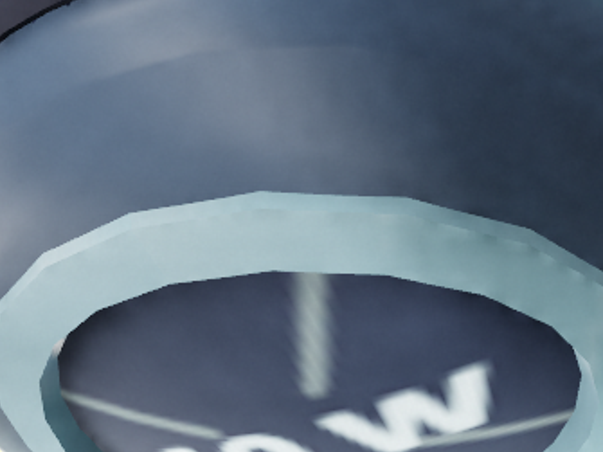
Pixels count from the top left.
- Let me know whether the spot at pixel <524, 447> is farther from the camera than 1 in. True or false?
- True.
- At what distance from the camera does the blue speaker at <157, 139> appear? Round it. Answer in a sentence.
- Looking through the camera, the blue speaker at <157, 139> is about 1 in away.
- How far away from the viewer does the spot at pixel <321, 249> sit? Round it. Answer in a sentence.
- The range from the camera to the spot at pixel <321, 249> is 1 in.
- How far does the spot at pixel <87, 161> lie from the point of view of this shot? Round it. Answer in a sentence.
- Measured from the camera, the spot at pixel <87, 161> is 1 in away.
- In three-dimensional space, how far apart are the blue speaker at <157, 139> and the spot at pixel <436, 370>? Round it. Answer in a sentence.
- A straight line from the blue speaker at <157, 139> to the spot at pixel <436, 370> would be 1 in long.
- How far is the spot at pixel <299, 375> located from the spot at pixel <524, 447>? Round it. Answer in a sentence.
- Between the spot at pixel <299, 375> and the spot at pixel <524, 447>, the distance is 1 in.
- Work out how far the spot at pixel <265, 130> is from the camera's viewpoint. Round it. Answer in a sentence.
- The camera sees the spot at pixel <265, 130> at a depth of 1 in.
